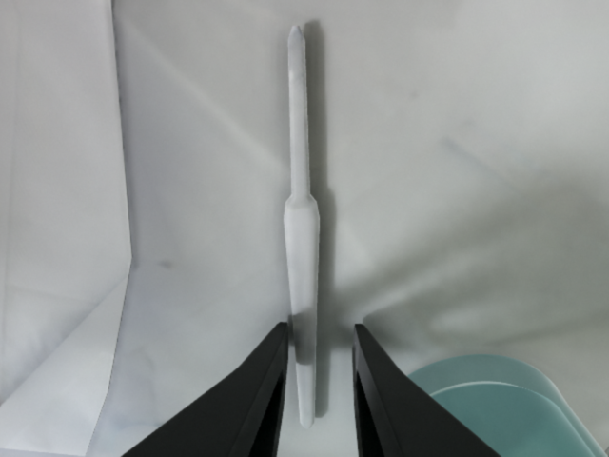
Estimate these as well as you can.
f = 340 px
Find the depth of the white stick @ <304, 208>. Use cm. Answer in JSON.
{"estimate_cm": 9.1}
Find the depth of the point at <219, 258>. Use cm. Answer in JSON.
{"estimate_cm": 10.6}
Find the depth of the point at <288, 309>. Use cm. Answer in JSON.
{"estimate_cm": 11.4}
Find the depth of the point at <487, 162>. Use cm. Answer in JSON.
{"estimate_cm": 8.9}
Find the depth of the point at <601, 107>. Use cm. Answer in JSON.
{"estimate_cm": 8.1}
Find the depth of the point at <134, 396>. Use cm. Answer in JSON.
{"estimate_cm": 13.6}
